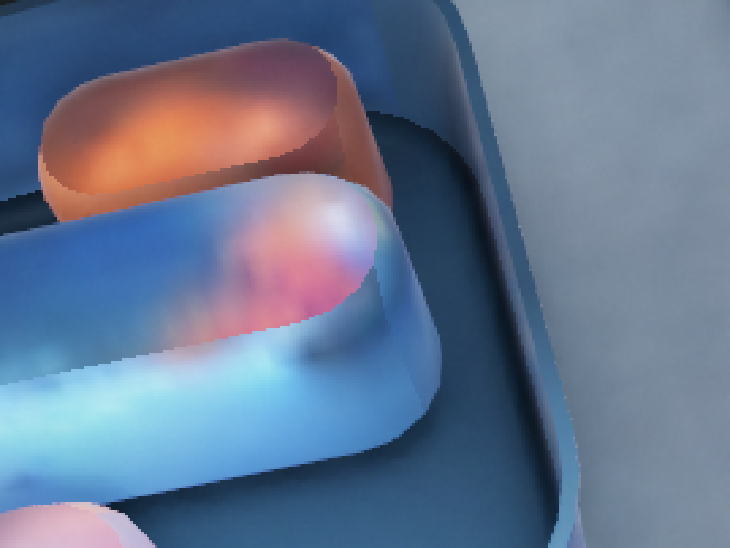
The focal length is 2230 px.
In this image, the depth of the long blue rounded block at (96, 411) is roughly 17.2 inches.
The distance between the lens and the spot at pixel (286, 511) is 18.8 inches.
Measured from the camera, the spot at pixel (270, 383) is 17.2 inches away.
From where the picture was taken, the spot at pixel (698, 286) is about 19.2 inches away.
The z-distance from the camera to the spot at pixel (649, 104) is 20.3 inches.
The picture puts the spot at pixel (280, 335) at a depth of 16.8 inches.
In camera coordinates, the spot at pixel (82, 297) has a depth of 17.1 inches.
